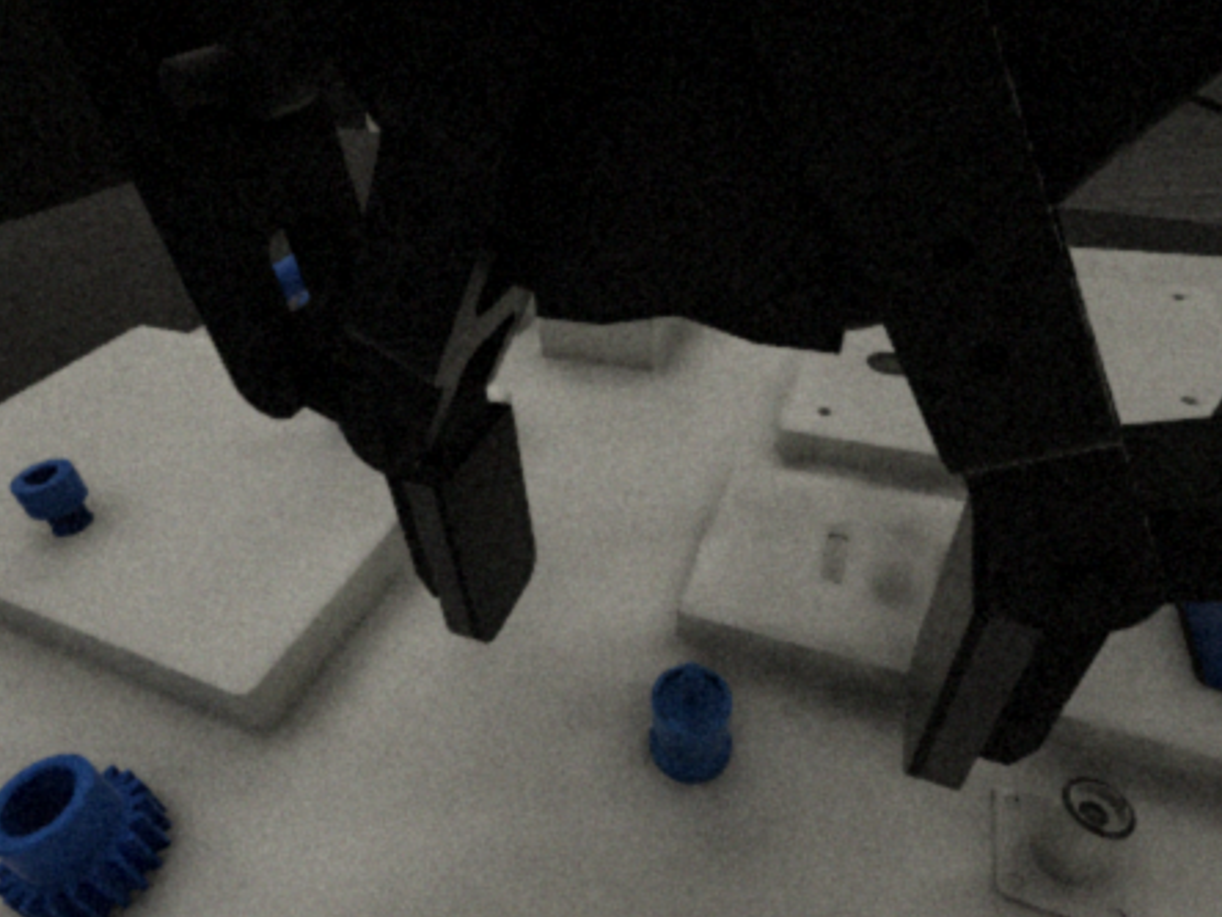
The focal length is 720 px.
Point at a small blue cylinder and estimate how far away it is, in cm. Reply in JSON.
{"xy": [61, 494], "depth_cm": 16.1}
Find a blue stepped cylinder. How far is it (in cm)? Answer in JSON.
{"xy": [678, 695], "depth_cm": 12.1}
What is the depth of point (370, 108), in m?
0.07
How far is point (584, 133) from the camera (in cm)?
6.2
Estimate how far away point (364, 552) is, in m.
0.15
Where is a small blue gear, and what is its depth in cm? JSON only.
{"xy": [86, 860], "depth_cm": 11.0}
